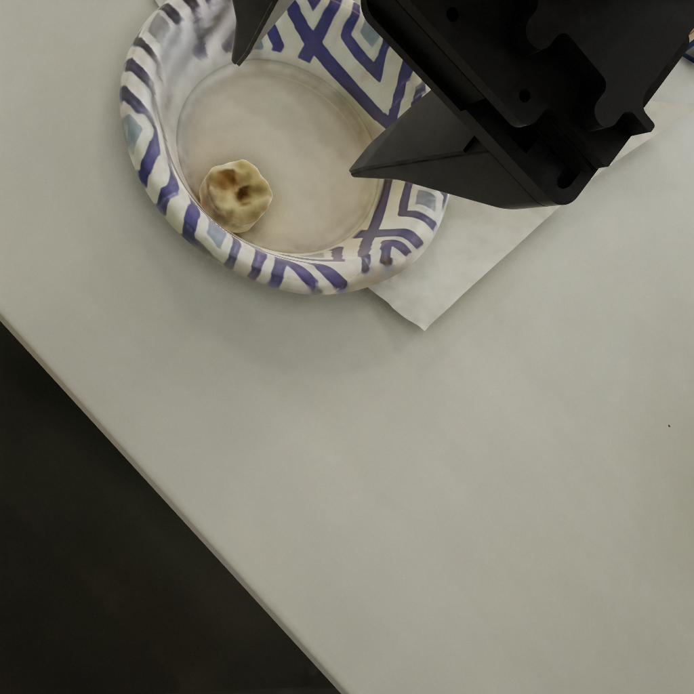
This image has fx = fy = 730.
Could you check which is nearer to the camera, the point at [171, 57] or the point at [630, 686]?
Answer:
point at [171, 57]
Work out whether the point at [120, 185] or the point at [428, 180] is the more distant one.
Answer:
point at [120, 185]
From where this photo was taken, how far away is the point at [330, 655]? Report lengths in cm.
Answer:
29.9
